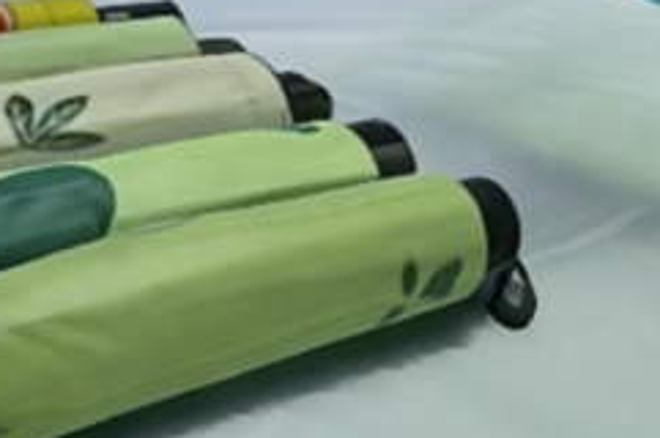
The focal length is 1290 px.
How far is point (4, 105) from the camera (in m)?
0.500
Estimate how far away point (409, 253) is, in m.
0.464
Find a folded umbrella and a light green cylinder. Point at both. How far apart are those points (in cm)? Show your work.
Folded umbrella: at (508, 247), depth ≈ 50.8 cm
Light green cylinder: at (39, 324), depth ≈ 38.4 cm
Difference in the image plane ≈ 15.8 cm
Depth difference = 50.8 - 38.4 = 12.4 cm
Straight-line distance = sqrt(difference in the image plane^2 + depth difference^2) = sqrt(15.8^2 + 12.4^2) = 20.1 cm
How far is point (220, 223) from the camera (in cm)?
43.4
